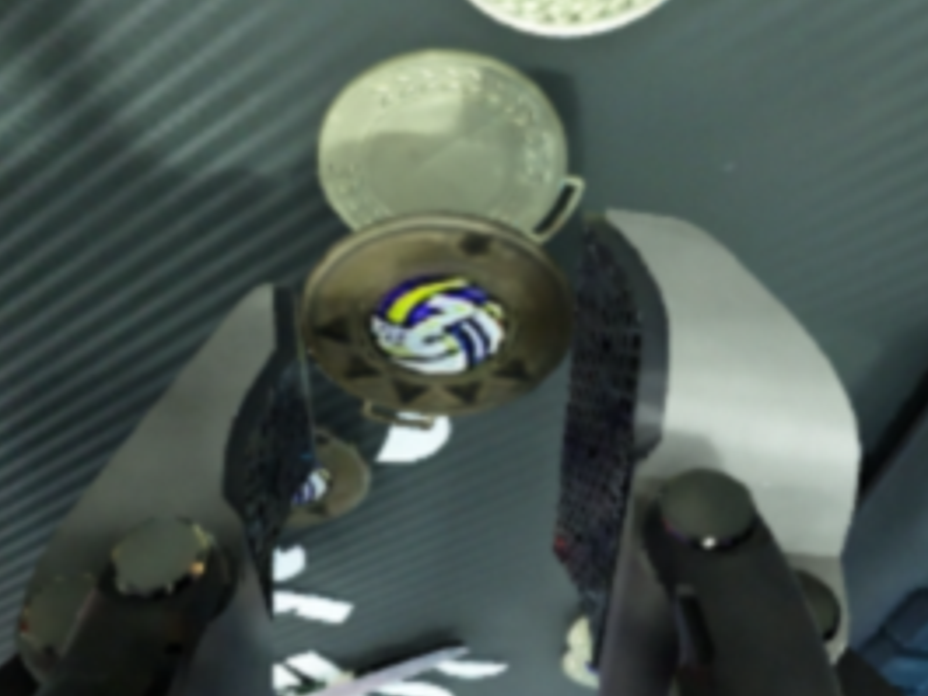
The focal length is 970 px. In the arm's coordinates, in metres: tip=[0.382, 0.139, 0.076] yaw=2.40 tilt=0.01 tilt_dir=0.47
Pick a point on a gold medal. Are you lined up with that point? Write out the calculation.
Gold medal: at (516, 162)
Going straight down, the gripper lands at: (438, 194)
Gap right in the picture: about 0.012 m
Gap up in the picture: about 0.006 m
Picture right, in the arm's axes = (cos(yaw), sin(yaw)) = (cos(2.40), sin(2.40)) = (-0.737, 0.675)
Picture up, in the arm's axes = (-sin(yaw), cos(yaw)) = (-0.675, -0.737)
Move = gap right * picture right + gap up * picture up = 0.012 * (-0.737, 0.675) + 0.006 * (-0.675, -0.737) = (-0.013, 0.004) m
Goal = tip + move = (0.382, 0.139) + (-0.013, 0.004) = (0.369, 0.143) m
Length of the move = sqrt((-0.013)^2 + 0.004^2) = 0.014 m
Lined up (within 0.02 m)? 0.014 < 0.02, so yes
